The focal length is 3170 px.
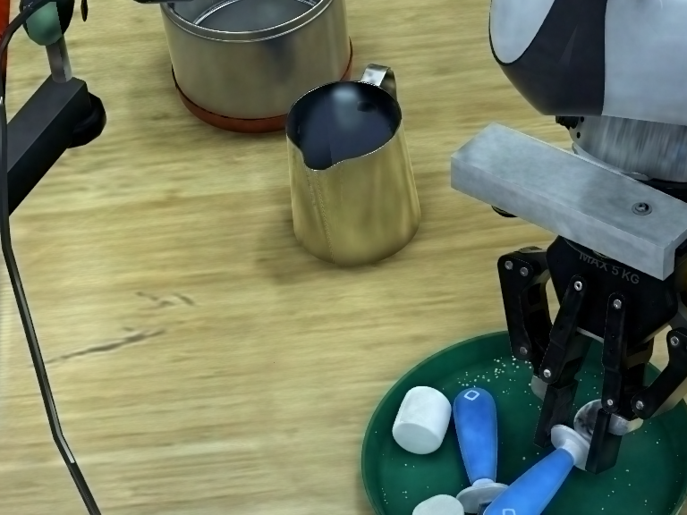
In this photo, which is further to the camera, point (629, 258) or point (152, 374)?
point (152, 374)

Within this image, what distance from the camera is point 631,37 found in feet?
4.90

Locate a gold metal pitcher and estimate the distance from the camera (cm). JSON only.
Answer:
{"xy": [368, 196], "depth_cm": 186.5}

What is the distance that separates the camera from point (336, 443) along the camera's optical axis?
1.80 meters

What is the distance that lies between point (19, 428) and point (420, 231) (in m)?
0.27

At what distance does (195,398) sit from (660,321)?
0.30 metres

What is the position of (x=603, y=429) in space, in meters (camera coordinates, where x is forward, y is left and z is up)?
(1.714, -0.140, -0.093)

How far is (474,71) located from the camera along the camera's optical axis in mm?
2012

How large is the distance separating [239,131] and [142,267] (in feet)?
0.41

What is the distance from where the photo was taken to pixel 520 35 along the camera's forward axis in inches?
59.33

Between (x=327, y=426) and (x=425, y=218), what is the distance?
0.17m

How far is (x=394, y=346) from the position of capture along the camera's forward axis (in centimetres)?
185.1

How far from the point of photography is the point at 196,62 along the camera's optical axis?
6.430ft

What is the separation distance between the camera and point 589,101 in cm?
151.4

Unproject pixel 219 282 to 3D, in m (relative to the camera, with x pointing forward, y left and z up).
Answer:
(1.903, 0.074, -0.015)

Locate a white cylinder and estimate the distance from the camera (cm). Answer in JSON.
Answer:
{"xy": [414, 414], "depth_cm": 177.0}

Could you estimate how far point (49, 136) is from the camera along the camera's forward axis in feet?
4.91

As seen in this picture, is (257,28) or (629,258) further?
(257,28)
